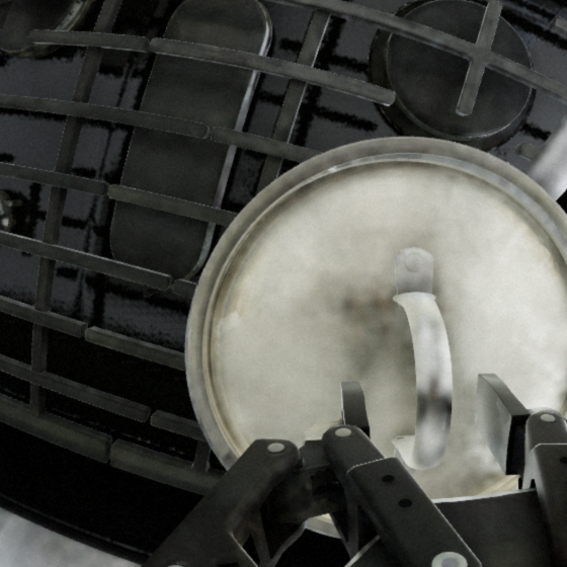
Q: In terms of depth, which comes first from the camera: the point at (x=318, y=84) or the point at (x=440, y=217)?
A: The point at (x=440, y=217)
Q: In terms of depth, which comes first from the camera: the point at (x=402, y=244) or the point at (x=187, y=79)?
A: The point at (x=402, y=244)
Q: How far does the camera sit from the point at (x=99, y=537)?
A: 27.4 cm
